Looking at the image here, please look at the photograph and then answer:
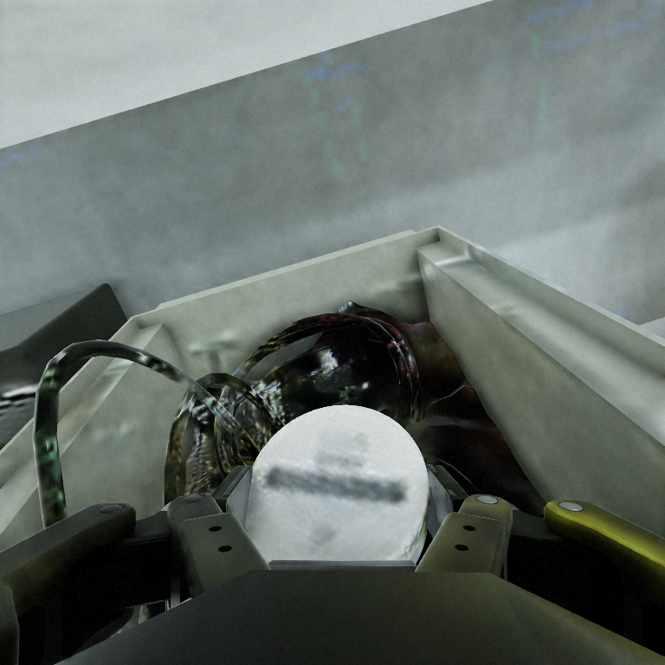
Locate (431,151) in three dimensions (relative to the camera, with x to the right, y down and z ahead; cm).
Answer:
(7.8, -14.3, 32.7)

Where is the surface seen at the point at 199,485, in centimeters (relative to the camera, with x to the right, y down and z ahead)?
(-7.1, 8.1, 22.0)

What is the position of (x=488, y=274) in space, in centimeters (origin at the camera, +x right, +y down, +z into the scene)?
(7.4, -2.7, 19.6)

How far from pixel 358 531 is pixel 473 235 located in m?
0.29

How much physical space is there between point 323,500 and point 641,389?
0.318 feet

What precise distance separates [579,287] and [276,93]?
31.8cm

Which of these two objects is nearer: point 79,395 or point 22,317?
point 79,395

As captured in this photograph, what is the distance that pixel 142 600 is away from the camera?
97 mm

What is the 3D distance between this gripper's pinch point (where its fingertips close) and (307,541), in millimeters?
29

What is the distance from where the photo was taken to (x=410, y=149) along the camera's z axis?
0.32m

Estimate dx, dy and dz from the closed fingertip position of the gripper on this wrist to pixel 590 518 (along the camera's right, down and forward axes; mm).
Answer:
(57, -17, -63)

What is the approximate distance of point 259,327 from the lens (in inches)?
10.97

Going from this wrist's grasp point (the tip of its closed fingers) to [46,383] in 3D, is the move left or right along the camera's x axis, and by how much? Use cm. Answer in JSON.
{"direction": "left", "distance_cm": 8.3}

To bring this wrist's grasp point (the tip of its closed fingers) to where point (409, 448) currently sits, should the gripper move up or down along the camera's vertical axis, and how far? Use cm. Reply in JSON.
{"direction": "up", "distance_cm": 1.9}

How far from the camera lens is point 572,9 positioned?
0.994 feet

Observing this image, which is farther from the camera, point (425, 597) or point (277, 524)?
point (277, 524)

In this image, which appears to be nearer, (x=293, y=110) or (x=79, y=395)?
(x=79, y=395)

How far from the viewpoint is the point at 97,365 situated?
0.22m

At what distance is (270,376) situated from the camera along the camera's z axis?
0.27m

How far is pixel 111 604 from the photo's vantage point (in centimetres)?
9.4

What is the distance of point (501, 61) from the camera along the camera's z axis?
30.9 centimetres

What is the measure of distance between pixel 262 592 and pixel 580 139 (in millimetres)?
414

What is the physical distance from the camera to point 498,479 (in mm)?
176

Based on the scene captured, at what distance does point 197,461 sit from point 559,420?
0.622ft

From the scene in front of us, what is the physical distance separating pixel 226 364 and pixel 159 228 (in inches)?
4.89

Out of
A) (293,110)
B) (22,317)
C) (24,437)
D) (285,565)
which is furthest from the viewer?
(293,110)

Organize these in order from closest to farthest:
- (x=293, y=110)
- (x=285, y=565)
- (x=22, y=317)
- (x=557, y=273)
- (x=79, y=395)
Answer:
(x=285, y=565) < (x=79, y=395) < (x=22, y=317) < (x=293, y=110) < (x=557, y=273)
